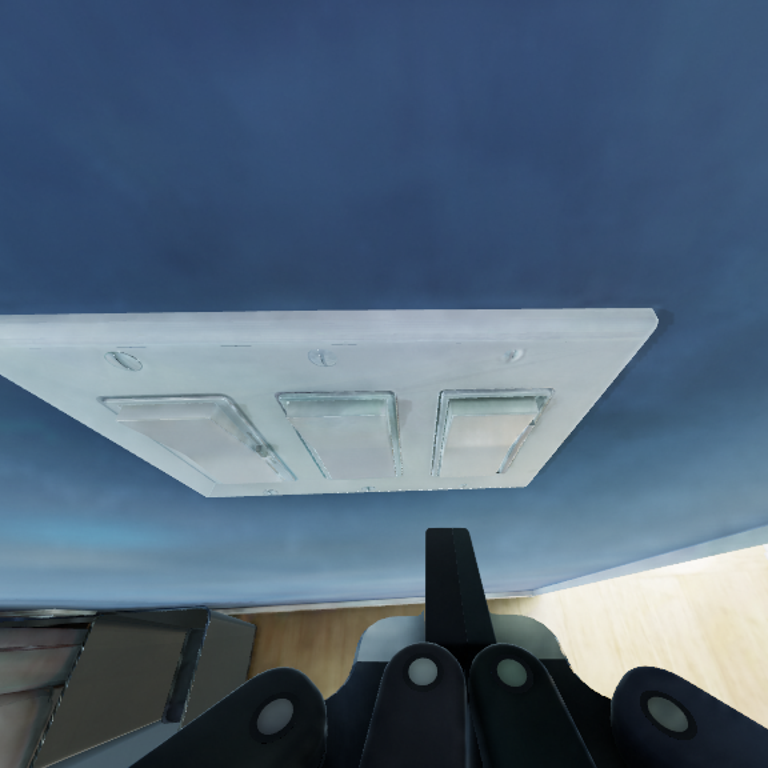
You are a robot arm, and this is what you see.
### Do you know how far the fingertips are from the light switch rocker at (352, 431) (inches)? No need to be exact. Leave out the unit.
2

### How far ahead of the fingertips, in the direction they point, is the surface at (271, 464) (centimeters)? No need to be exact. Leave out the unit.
4

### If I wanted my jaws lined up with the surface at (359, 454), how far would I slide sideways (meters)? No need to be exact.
0.03 left

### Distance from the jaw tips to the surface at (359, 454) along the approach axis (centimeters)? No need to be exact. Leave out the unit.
3

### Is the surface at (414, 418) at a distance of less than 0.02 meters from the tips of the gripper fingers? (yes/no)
no

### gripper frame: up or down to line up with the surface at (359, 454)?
up

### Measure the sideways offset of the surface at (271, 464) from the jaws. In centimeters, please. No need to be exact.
7 left

